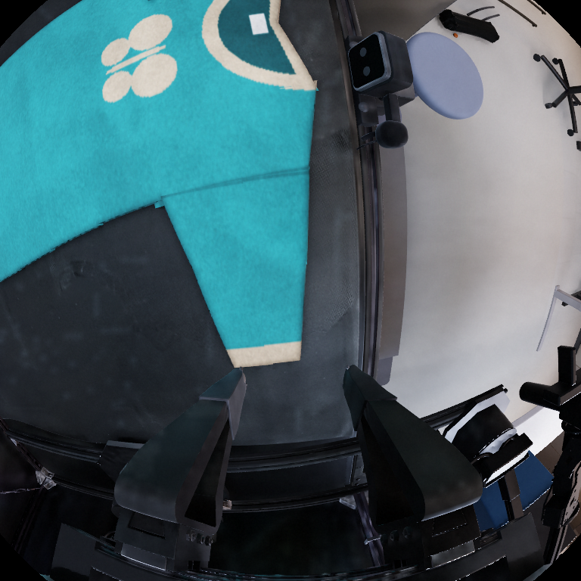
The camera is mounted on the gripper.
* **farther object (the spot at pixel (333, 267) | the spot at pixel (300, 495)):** the spot at pixel (300, 495)
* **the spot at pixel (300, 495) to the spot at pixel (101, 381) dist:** 0.38m
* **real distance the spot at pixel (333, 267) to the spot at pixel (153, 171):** 0.17m
